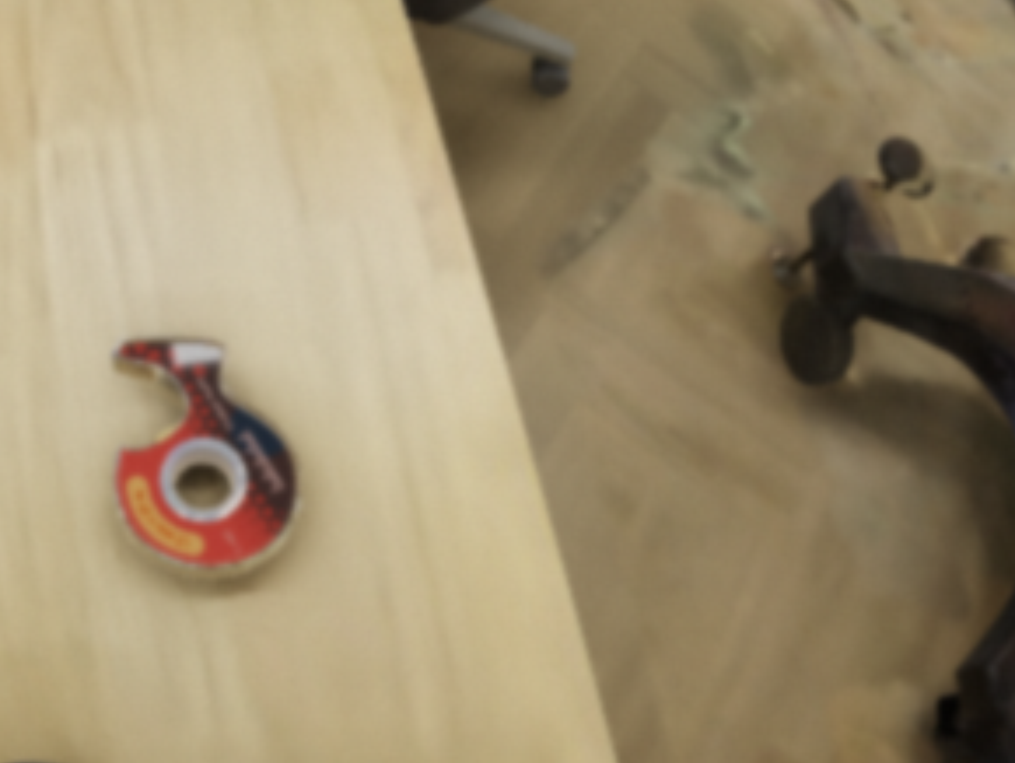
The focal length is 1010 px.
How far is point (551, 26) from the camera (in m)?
1.403
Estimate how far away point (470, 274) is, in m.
0.407
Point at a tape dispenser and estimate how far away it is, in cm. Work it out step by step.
Location: (215, 439)
Endpoints: (115, 456), (296, 456)
Size in the image = 296 − 115 = 181 px
True size ≈ 6.2 cm
Distance = focal length × true size ÷ size in the image = 1010 × 6.2 ÷ 181 = 34.6 cm
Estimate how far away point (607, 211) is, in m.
1.302
